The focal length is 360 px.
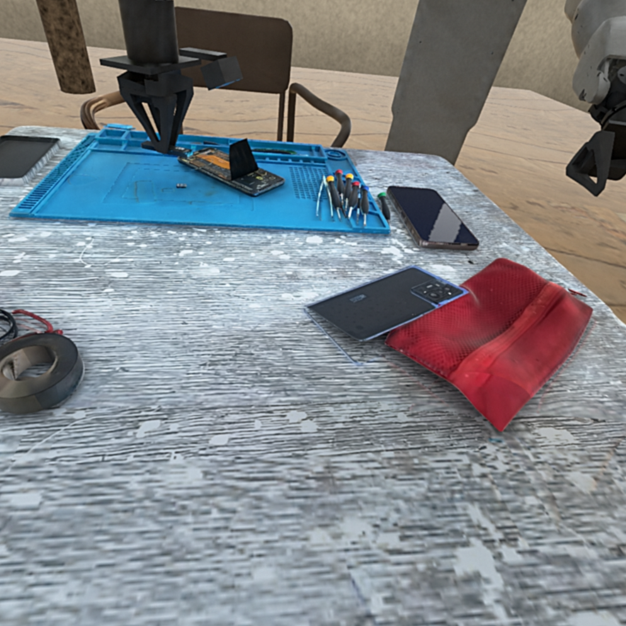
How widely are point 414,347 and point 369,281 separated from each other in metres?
0.115

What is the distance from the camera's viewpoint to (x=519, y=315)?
38.1 cm

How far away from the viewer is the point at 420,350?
31.0 cm

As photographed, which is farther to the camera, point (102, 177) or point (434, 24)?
point (434, 24)

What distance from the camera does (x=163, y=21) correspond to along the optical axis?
38.3 centimetres

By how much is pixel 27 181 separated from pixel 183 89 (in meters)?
0.249

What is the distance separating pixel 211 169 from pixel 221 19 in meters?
0.843

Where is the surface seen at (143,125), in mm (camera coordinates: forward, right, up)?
(450, -213, 237)

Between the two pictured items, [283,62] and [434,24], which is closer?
[434,24]

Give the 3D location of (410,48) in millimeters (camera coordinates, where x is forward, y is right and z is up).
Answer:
(769, 193, 531)

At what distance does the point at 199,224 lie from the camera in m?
0.442

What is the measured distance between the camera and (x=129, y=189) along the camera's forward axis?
48.7 centimetres

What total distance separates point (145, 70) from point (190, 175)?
6.89 inches

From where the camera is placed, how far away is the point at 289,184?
56.7 cm

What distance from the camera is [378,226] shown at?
500 millimetres

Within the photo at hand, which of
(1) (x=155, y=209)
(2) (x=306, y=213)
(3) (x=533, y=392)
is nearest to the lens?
(3) (x=533, y=392)

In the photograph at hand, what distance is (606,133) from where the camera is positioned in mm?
507
